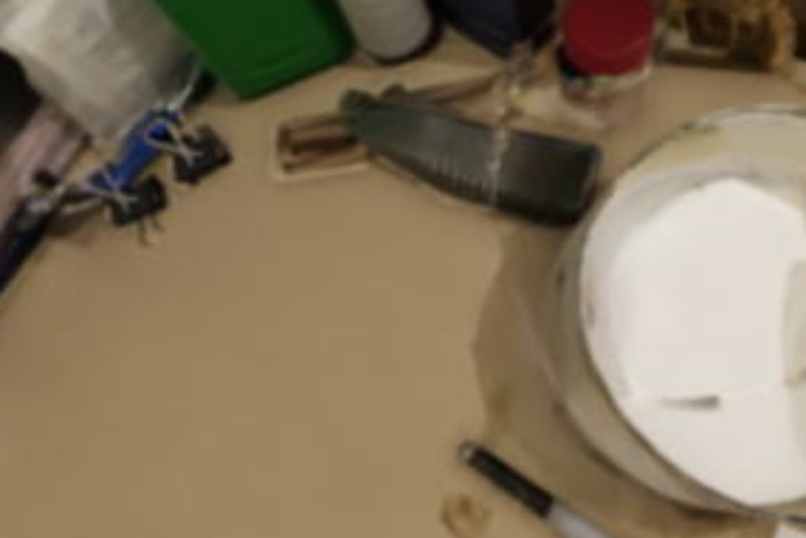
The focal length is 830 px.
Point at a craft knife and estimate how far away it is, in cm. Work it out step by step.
Pixel: (514, 173)
Opposite edges: (282, 131), (594, 183)
Size in the image = √((594 - 282)² + (183 - 131)²) = 316 px
True size ≈ 15.7 cm
Depth = focal length · true size / size in the image = 830 · 15.7 / 316 = 41.2 cm
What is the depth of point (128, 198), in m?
0.403
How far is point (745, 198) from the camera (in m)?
0.359
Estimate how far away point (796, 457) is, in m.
0.320
